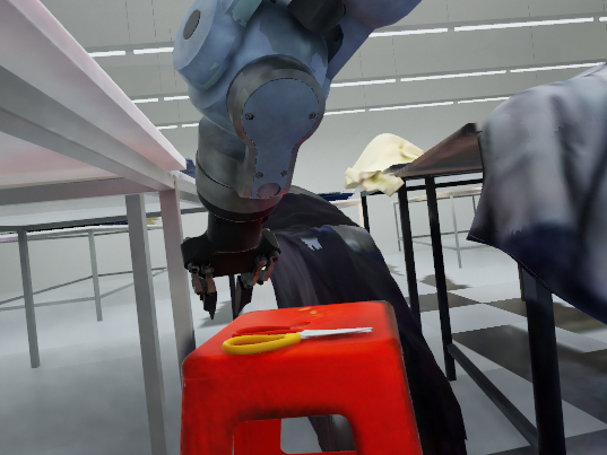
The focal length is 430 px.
> I'm wondering how far the point at x=254, y=361 is from the point at x=282, y=67. (in centimetres)
Approximately 38.3 cm.
> distance camera the point at x=415, y=367
(in centimetres)
Approximately 85.6 cm.
> From where this photo was taken, how far away is the point at x=569, y=261 in centimetres?
Approximately 52.3 cm.
